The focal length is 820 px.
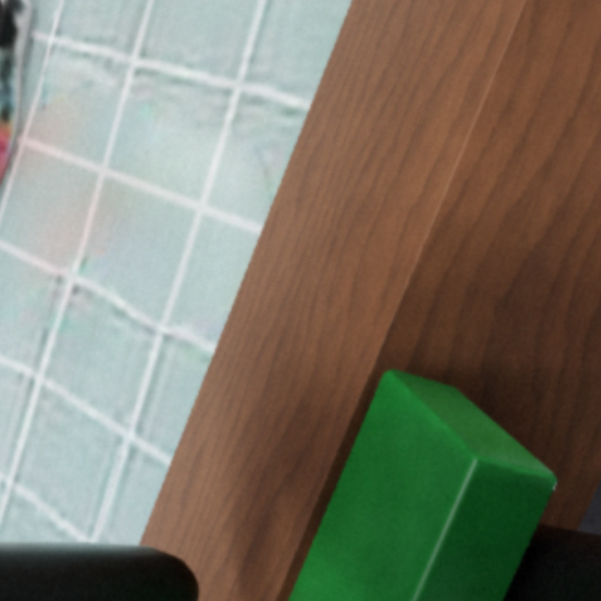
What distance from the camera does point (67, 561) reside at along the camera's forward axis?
9.9cm

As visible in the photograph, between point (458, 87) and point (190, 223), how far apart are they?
0.162 meters

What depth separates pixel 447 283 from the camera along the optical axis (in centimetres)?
10.7

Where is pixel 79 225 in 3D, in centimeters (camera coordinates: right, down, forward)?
(-7.6, -2.6, 29.0)

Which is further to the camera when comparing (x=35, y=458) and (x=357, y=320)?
(x=35, y=458)

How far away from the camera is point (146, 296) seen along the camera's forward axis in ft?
0.884

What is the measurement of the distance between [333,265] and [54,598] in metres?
0.062

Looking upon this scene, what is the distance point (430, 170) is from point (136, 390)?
0.180 metres

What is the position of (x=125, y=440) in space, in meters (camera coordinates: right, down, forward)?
(-0.055, 0.044, 0.270)

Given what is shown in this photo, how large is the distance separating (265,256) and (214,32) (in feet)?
0.408

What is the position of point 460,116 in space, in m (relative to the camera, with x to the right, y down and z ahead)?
(0.021, -0.024, 0.106)

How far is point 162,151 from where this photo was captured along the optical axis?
0.887ft

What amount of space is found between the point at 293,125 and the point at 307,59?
0.020m

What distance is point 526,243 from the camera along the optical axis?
0.357 ft

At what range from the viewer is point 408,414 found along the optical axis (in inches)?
3.91

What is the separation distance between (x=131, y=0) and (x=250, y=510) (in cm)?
21.0

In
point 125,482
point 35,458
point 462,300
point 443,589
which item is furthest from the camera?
point 35,458

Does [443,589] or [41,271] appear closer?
[443,589]

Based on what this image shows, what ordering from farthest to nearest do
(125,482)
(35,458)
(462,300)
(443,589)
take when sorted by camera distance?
(35,458) → (125,482) → (462,300) → (443,589)

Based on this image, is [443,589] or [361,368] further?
[361,368]

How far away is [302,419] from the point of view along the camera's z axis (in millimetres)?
124

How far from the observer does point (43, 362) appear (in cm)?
29.5

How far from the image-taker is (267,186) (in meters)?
0.245
